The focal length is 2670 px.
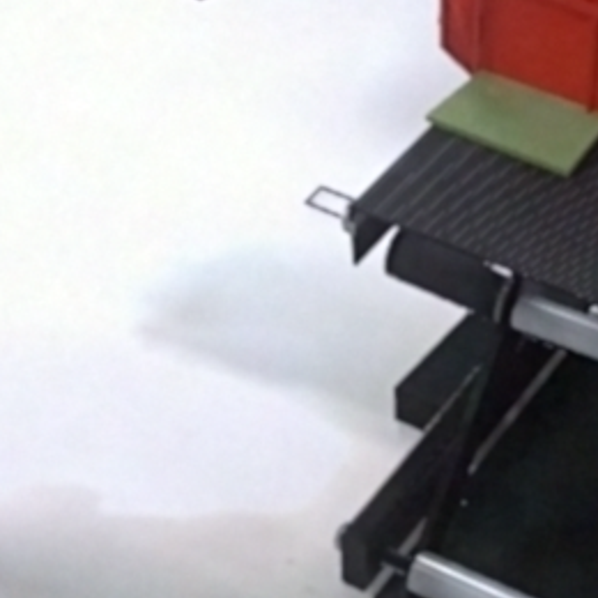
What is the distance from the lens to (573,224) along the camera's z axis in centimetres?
135.9

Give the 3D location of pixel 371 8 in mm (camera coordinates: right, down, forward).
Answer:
(54, -216, 1977)

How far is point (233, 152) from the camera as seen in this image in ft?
6.084

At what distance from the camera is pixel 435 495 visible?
1531 mm

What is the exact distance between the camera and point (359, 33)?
195.4 cm

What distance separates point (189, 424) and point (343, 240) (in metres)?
0.197

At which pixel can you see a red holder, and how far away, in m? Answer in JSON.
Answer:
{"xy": [571, 44], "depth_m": 1.400}

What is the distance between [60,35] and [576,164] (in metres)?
0.667

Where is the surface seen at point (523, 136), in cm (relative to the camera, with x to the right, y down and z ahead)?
(11.8, -8.5, 140.3)

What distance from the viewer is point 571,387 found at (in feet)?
5.458

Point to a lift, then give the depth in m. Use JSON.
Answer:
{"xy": [566, 560], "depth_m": 1.558}

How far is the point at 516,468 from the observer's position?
5.294 ft

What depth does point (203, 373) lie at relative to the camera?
1.690 metres

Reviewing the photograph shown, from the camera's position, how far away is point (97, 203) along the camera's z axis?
181.7 centimetres
